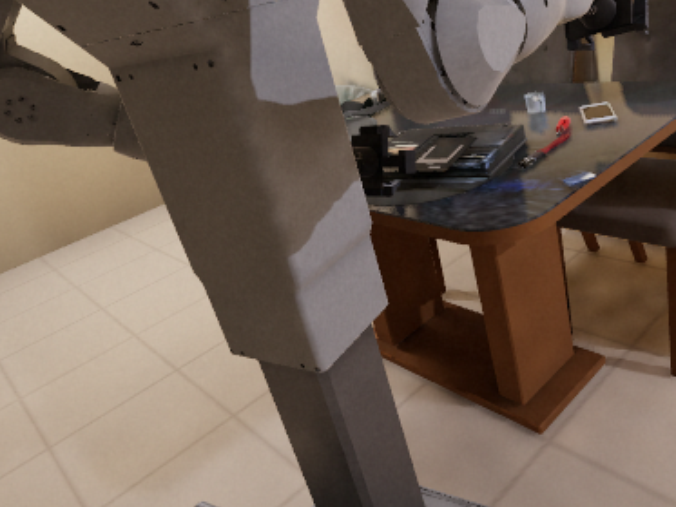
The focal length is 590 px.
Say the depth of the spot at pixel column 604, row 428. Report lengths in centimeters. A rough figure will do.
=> 149
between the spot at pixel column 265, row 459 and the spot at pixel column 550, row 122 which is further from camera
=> spot at pixel column 265, row 459
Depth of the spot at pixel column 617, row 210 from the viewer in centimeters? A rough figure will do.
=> 149
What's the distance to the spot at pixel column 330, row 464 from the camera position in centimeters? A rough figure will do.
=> 86
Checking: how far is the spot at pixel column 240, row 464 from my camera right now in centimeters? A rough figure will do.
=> 181
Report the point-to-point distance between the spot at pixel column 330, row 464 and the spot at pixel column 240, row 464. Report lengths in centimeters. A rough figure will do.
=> 103
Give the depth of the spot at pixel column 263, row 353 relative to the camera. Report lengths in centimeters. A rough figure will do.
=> 78
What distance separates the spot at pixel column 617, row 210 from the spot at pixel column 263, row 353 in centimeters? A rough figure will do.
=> 111
